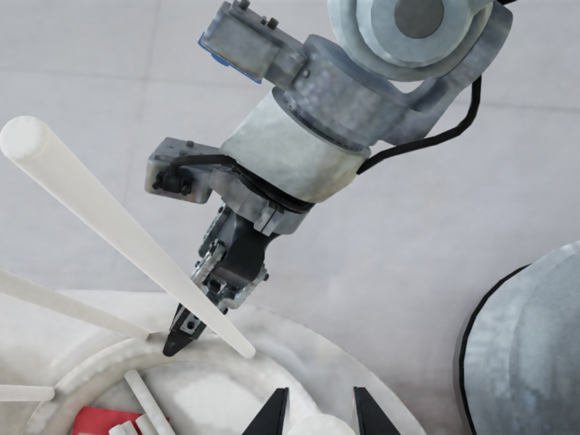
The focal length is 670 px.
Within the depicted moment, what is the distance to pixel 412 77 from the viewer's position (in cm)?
38.6

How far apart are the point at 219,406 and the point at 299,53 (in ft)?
0.913

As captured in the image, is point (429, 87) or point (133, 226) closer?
point (133, 226)

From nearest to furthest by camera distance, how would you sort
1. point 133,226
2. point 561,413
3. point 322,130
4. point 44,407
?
1. point 133,226
2. point 322,130
3. point 44,407
4. point 561,413

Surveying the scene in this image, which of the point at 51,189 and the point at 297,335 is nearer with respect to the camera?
the point at 51,189

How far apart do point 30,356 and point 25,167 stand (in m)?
0.444

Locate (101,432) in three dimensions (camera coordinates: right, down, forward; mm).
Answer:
(-142, 162, 511)

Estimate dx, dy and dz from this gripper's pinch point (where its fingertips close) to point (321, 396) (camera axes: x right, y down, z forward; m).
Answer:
(0.019, 0.108, 0.403)

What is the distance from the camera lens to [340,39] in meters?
0.387

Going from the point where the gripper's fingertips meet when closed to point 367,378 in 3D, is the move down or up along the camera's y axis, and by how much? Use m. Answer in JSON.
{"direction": "down", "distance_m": 0.095}

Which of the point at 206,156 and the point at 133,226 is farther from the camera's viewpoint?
the point at 206,156

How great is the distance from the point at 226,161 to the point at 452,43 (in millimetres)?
149

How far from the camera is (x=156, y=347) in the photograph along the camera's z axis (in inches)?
19.84

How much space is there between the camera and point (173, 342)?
0.494 m

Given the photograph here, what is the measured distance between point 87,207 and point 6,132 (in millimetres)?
33

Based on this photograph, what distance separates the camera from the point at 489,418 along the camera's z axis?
707 mm

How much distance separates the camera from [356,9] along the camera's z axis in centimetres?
36.7

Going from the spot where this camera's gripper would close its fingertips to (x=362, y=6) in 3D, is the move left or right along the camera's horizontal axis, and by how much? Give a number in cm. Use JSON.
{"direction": "right", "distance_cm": 3.4}

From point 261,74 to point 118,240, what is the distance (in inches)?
8.93

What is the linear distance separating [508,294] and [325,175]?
0.389 metres

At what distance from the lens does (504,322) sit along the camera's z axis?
69.2 centimetres

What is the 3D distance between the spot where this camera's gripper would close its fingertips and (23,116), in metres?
0.079

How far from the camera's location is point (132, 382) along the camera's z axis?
1.686 ft

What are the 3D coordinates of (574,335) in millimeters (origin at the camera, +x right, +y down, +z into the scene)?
(282, 117, 651)

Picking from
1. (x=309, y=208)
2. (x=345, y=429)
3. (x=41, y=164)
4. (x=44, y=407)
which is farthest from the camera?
(x=44, y=407)

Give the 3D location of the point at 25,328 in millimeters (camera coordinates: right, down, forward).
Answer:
(-210, 88, 543)

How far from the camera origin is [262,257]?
0.434 m
